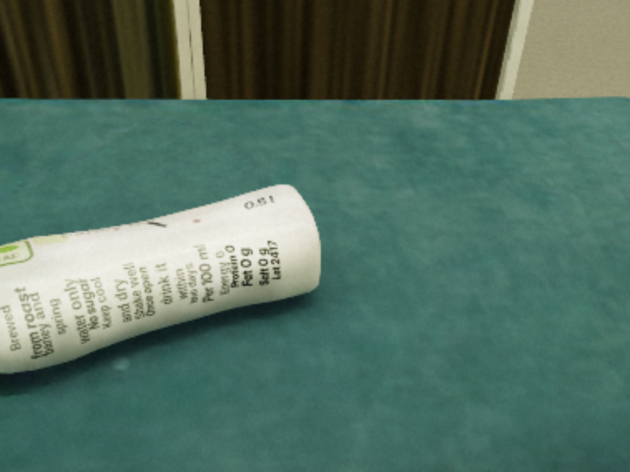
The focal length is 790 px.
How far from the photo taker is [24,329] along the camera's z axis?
1.303 feet

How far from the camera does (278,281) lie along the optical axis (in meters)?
0.451

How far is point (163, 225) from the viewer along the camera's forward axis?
0.438 meters

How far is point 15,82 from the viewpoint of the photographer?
2.968ft

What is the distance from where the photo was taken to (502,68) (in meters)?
1.375

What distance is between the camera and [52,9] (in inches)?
36.31

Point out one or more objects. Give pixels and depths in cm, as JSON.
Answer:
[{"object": "white bottle", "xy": [68, 273], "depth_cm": 40.7}]

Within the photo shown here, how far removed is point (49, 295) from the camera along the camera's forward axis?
0.400 m

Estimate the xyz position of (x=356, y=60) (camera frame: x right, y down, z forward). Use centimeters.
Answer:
(7.2, -27.3, 127.3)

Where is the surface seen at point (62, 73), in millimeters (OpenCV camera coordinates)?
(-282, -181, 966)

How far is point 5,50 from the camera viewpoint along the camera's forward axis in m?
0.880
